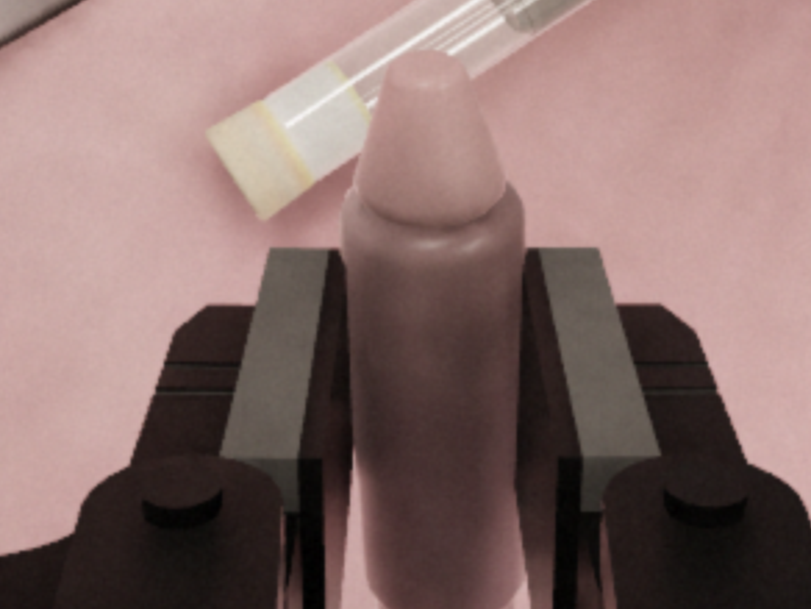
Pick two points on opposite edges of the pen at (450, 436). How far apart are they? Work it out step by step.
Actual span ≈ 1.4 cm
Edge pixels: (353, 434), (516, 438)
Span in pixels = sqrt((516 - 353)^2 + (438 - 434)^2) = 163 px
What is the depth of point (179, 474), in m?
0.097
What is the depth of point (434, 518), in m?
0.138
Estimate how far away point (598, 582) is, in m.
0.097
